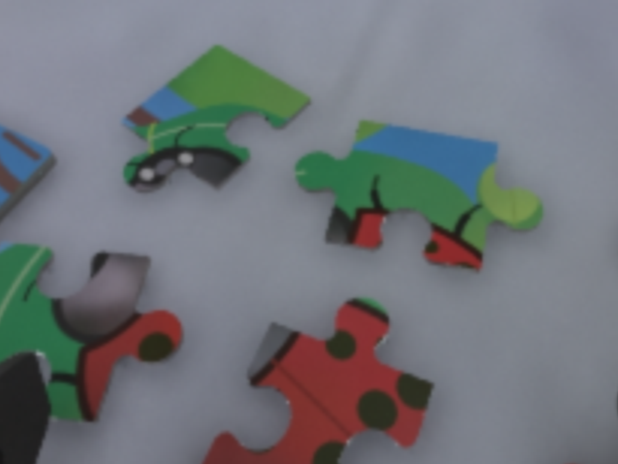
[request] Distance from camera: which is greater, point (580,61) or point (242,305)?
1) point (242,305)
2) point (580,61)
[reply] 2
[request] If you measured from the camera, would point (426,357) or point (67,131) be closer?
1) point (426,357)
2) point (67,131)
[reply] 1
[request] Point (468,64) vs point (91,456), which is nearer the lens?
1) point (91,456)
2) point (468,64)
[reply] 1
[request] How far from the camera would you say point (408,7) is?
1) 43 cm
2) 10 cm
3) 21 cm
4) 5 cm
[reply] 3
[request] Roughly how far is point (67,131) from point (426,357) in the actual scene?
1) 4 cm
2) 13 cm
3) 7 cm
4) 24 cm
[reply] 2
